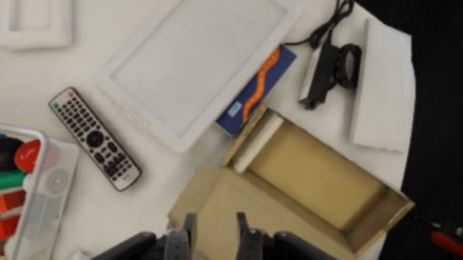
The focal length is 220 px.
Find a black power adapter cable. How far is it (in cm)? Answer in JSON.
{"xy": [342, 79], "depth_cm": 37.9}
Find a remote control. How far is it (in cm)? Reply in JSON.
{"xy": [84, 125], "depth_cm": 37.1}
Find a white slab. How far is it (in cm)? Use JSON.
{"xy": [381, 97], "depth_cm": 39.2}
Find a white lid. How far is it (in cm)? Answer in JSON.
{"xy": [214, 14], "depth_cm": 37.8}
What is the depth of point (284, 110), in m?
0.409
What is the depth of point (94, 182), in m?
0.380
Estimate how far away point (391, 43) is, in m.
0.410
